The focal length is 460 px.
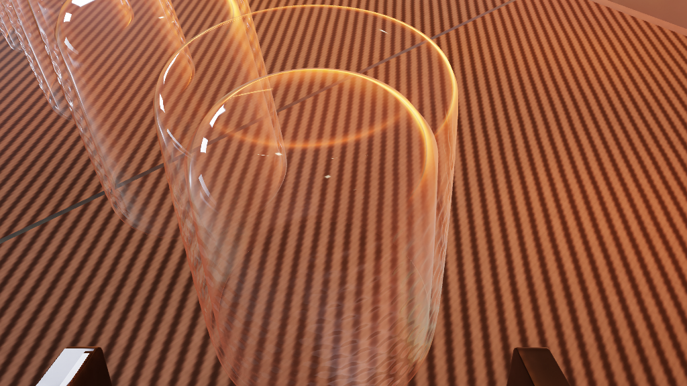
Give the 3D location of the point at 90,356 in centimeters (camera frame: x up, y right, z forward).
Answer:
(-3.3, -5.0, 9.2)

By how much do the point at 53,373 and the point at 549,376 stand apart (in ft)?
0.31

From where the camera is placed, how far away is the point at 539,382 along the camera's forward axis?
0.282 ft

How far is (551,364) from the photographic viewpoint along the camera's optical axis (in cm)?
9.0

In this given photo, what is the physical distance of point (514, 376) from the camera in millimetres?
95

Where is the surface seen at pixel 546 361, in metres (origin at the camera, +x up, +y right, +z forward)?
(-0.033, 0.040, 0.091)

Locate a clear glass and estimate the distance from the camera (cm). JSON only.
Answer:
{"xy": [362, 158], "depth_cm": 7.5}

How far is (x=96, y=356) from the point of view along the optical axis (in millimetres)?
94

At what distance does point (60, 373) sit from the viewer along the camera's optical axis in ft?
0.29

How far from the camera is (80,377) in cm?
8.8

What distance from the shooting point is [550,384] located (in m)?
0.09

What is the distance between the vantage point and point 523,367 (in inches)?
3.56
